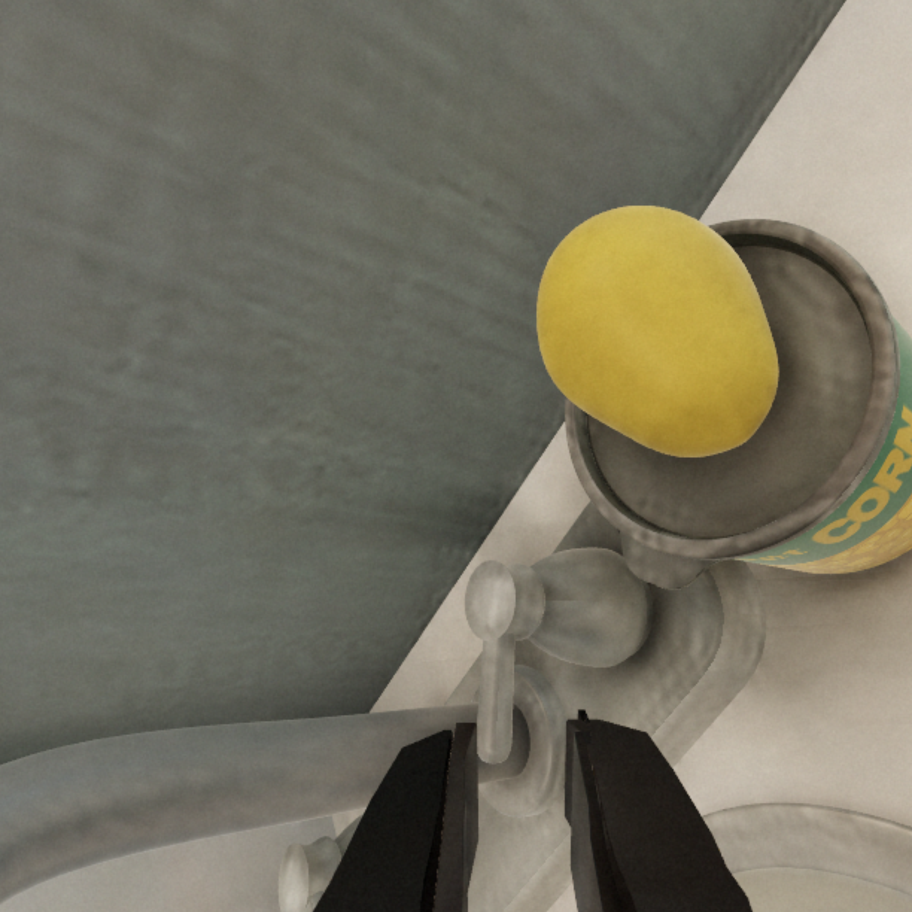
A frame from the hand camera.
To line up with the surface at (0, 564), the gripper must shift left.
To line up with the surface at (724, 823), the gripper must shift right.
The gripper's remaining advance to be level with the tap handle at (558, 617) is 0.034 m.
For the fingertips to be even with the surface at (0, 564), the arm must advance 0.048 m.
